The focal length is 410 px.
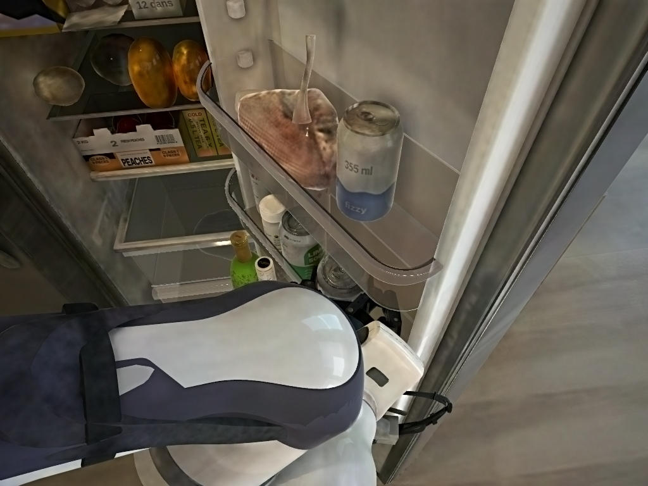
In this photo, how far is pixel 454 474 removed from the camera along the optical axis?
1269 millimetres

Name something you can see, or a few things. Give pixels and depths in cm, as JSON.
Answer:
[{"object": "beige oval food", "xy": [57, 79], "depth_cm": 80.4}, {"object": "grey blue container", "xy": [370, 194], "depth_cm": 43.1}]

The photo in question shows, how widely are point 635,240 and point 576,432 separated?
971mm

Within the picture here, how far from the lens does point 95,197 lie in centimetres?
101.4

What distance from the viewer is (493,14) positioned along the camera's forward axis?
0.29m

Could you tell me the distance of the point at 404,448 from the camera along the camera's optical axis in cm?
82.3

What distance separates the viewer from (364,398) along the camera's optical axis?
34.1cm

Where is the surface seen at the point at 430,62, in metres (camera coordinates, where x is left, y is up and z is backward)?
(-0.092, 0.155, -0.356)

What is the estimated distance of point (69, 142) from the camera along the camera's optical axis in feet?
3.03

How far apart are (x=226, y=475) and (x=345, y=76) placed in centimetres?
39.9

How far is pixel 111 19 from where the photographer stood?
0.70 metres

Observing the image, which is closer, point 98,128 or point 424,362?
point 424,362

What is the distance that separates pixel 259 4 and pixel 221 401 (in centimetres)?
49.1

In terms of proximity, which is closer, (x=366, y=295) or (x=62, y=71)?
(x=366, y=295)

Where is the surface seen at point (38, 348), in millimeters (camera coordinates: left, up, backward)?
(105, -39, -152)

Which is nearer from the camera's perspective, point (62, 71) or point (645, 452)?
point (62, 71)

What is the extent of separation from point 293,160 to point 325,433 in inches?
13.39

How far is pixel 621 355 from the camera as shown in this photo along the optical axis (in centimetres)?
150.1
